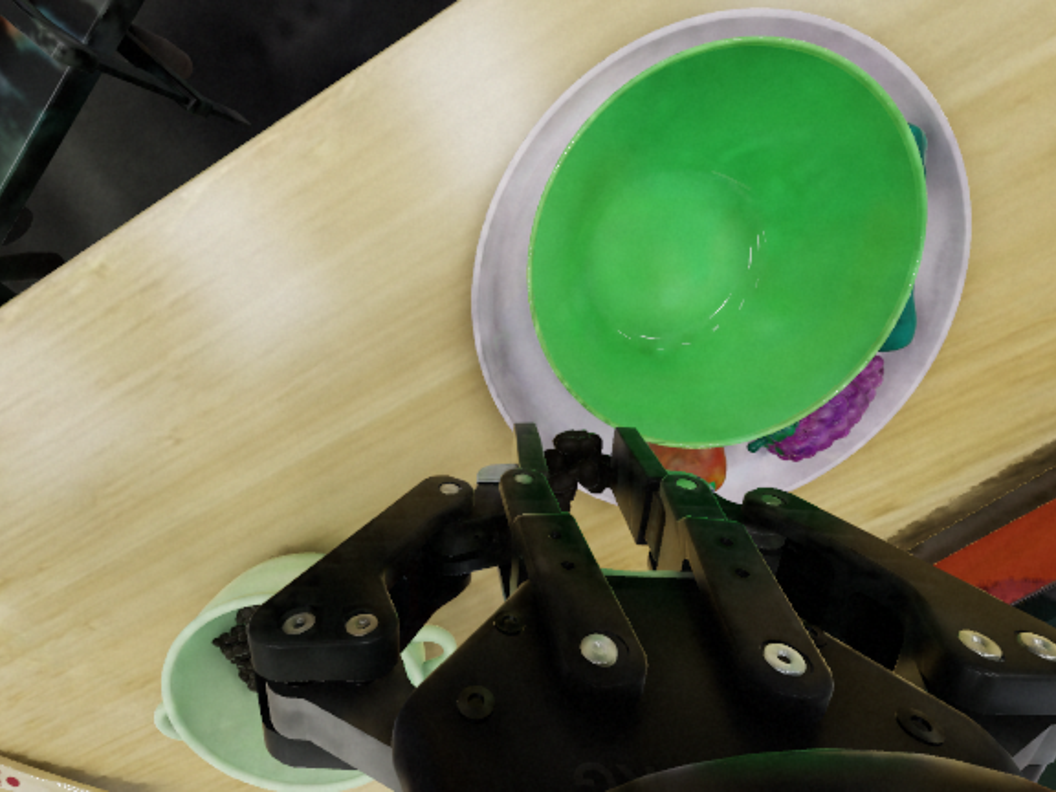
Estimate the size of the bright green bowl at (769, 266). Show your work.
Actual size ≈ 15.8 cm
Edges: (595, 110), (858, 373)
Apparent size = √((858 − 595)² + (373 − 110)²) = 372 px
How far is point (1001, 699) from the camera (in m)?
0.076
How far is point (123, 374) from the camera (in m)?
0.286
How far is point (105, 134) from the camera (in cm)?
97.9
